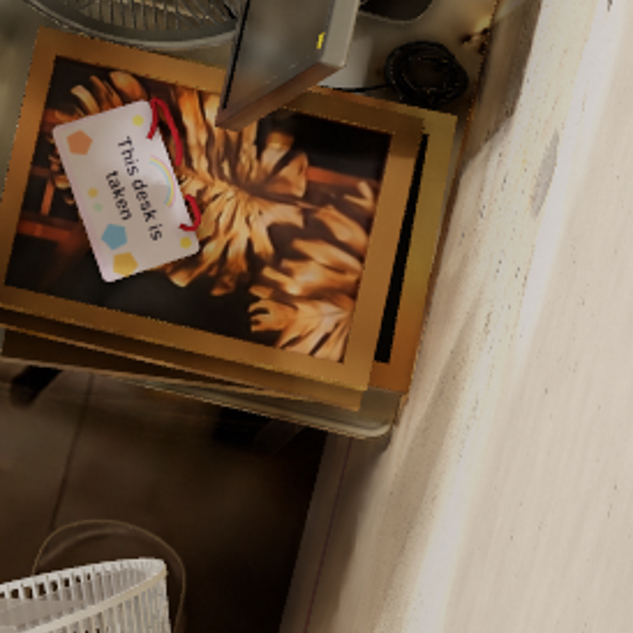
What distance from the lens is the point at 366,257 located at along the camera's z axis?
4.519m

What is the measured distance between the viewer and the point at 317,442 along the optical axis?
527.3 cm

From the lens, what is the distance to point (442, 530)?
400.3cm

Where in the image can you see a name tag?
(130,232)

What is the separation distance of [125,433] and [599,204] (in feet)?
5.724

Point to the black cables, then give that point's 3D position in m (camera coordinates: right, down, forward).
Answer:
(423, 49), at (0.087, -0.217, 4.609)

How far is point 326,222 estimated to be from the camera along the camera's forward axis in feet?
14.828

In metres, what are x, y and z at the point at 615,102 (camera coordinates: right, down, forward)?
(0.191, -0.136, 3.612)

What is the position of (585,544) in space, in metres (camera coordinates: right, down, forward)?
(0.151, 0.128, 3.196)

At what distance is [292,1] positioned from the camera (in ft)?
14.104

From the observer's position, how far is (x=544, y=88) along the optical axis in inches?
161.06

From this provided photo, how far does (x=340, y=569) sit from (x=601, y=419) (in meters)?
1.500

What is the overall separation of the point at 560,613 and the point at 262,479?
6.702ft

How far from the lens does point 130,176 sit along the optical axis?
14.771 ft

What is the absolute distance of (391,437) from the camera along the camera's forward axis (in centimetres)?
459.5
